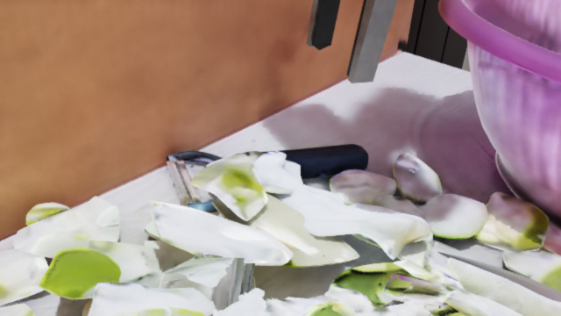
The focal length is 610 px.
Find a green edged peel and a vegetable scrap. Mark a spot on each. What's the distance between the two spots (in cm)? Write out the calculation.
Green edged peel: pixel (518, 231), depth ≈ 34.9 cm
Vegetable scrap: pixel (363, 183), depth ≈ 37.9 cm
Gap across the image ≈ 8.9 cm
Depth gap = 37.9 - 34.9 = 3.0 cm
Distance = √(gap across the image² + depth gap²) = √(8.9² + 3.0²) = 9.4 cm
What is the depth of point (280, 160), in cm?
35.2
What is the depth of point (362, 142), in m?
0.458
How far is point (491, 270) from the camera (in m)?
0.313
